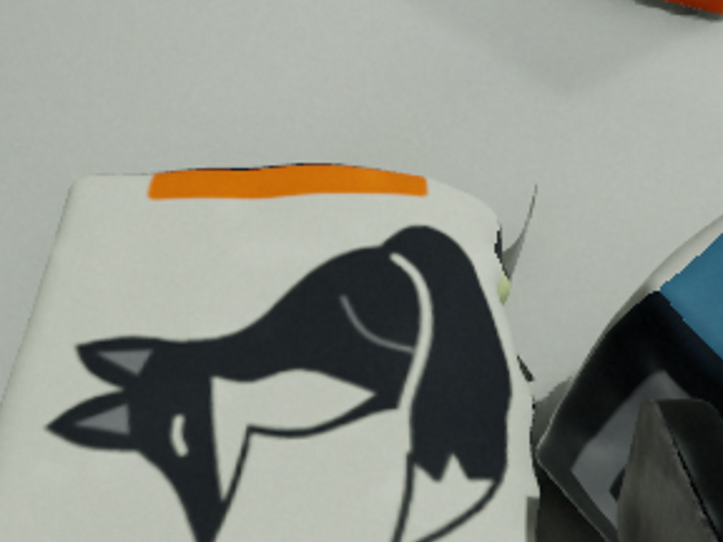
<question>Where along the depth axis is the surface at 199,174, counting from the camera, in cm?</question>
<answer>That's 13.1 centimetres.</answer>
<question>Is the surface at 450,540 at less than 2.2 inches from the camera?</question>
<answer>Nope</answer>
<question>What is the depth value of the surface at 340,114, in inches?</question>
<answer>9.8 inches, roughly.</answer>
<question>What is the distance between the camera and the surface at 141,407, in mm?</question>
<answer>Approximately 107 millimetres.</answer>
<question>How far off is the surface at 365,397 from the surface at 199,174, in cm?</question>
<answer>It's about 5.0 centimetres.</answer>
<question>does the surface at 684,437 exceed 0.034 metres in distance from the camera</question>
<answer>Yep</answer>
